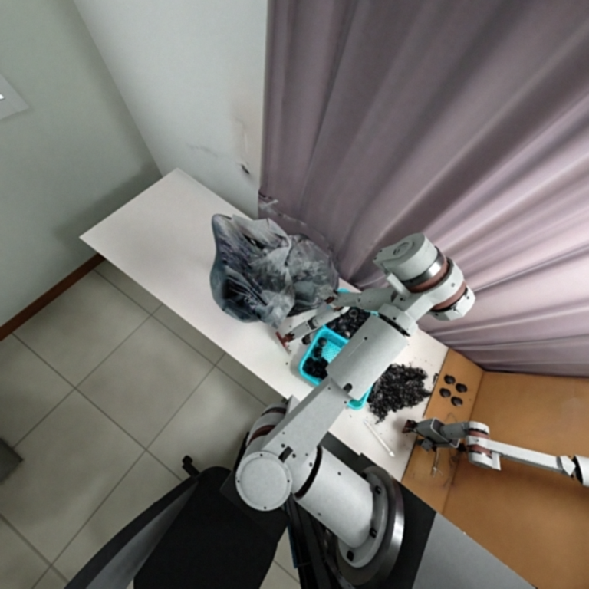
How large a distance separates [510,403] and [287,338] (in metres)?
0.889

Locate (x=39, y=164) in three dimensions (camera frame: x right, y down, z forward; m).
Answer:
(-1.268, -0.646, 1.097)

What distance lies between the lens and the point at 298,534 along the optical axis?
2.518 feet

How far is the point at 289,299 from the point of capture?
32.11 inches

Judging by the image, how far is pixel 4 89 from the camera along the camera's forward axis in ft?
2.870

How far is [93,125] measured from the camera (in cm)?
117.7

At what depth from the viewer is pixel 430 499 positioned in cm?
81.0

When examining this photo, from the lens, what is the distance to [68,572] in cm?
112.7

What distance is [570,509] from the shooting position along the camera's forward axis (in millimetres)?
586

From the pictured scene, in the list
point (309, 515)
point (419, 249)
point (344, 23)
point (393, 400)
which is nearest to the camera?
point (419, 249)

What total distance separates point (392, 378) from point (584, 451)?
0.518 meters

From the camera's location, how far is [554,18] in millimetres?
296

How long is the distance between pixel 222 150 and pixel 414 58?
907 mm

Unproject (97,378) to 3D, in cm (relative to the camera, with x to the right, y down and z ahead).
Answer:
(-127.8, 54.4, 142.8)

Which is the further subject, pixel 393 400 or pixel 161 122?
pixel 161 122

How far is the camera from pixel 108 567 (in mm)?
442

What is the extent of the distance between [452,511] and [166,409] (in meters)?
1.528

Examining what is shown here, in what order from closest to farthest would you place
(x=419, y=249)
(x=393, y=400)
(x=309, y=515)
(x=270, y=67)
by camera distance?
(x=419, y=249)
(x=270, y=67)
(x=309, y=515)
(x=393, y=400)

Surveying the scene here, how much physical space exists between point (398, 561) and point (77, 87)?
1961 mm

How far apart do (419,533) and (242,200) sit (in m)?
1.404

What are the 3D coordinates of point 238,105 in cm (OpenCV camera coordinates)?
(-20.8, -69.8, 81.5)

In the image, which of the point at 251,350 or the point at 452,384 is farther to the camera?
the point at 452,384

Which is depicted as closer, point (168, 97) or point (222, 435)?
point (168, 97)
